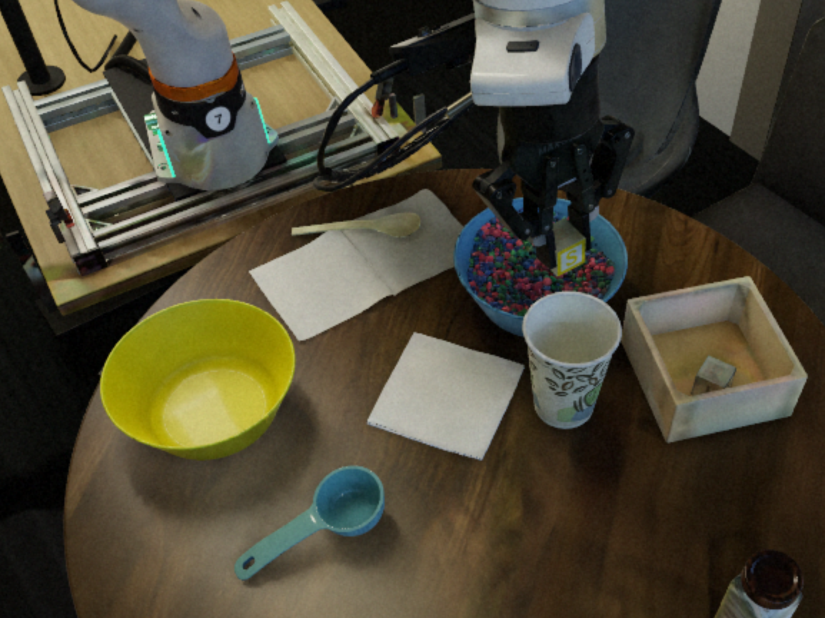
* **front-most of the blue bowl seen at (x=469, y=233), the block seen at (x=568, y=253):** block
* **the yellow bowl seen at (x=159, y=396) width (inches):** 6.3
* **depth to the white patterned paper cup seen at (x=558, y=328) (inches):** 35.8
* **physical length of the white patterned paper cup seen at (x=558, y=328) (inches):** 5.0
